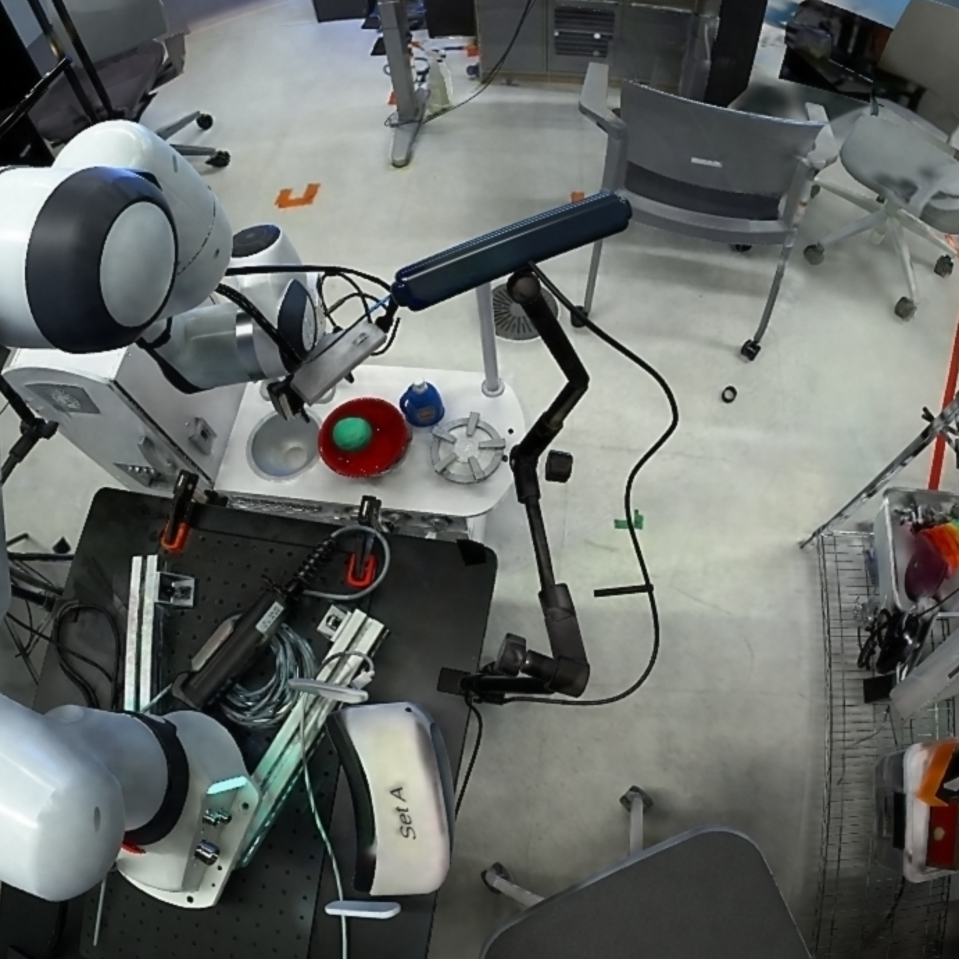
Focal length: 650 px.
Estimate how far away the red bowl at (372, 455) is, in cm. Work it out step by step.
True span ≈ 15.8 cm
Edge pixels: (331, 468), (393, 406)
Span in the image = √((393 − 331)² + (468 − 406)²) = 88 px
Distance from the camera = focal length × true span ÷ span in the image = 650 × 15.8 ÷ 88 = 116.7 cm
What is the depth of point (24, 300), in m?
0.263
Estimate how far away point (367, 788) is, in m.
0.549
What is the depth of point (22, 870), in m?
0.251
